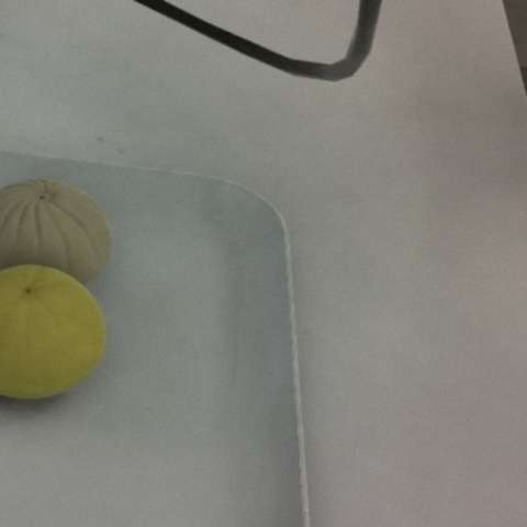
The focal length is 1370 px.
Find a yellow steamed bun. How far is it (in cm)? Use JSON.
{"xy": [24, 328], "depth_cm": 46.9}
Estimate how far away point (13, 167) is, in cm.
57.8
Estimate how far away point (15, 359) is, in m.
0.468
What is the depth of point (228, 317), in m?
0.535
